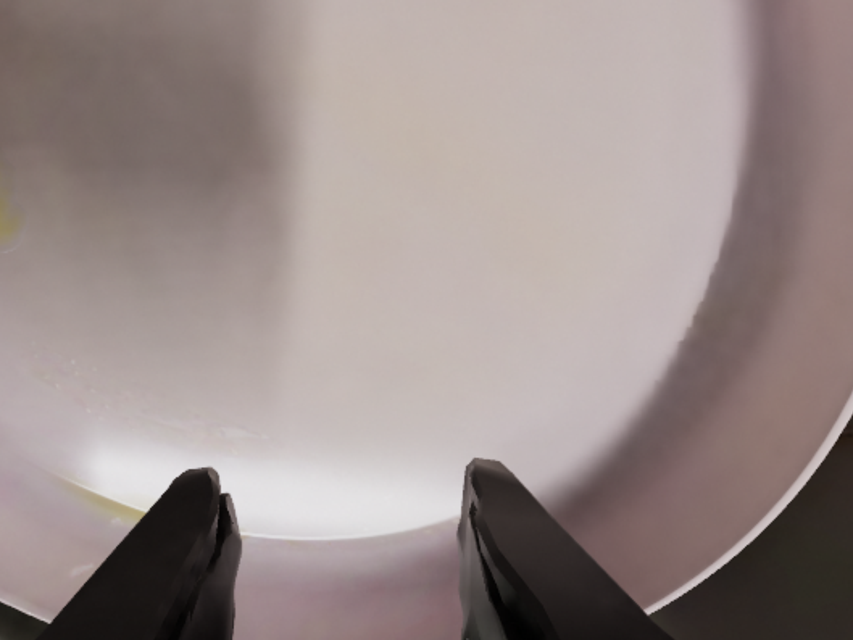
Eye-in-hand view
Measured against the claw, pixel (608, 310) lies right.
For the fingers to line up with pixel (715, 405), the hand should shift 2 in right.
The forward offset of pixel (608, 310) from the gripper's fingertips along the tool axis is 2 in.
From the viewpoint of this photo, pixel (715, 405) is 5 in away.
